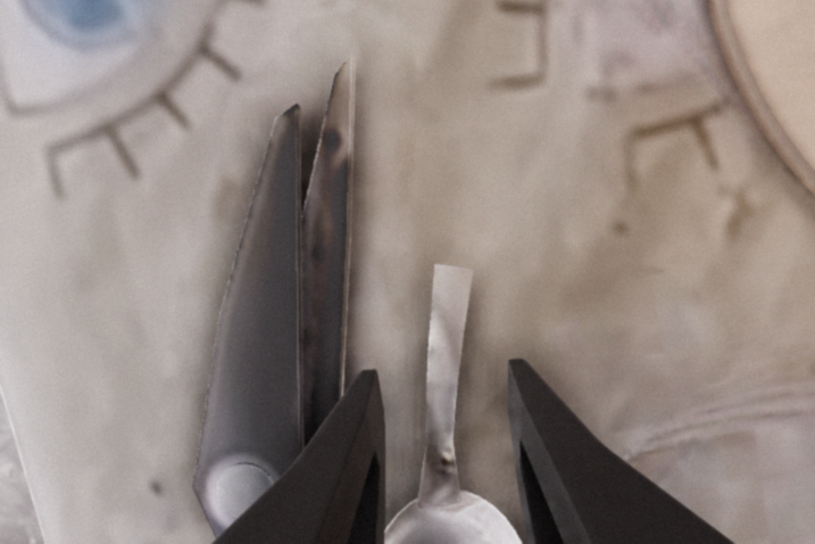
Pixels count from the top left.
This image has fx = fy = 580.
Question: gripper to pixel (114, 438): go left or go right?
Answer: Left

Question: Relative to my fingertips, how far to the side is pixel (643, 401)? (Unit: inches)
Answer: 1.7 in to the right

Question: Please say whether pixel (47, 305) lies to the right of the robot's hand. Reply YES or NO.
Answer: NO

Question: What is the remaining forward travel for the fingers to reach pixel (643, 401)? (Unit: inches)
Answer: 0.2 in

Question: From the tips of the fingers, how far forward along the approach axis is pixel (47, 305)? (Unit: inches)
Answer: 0.8 in

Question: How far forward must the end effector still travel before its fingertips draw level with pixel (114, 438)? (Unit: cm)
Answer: 0.6 cm

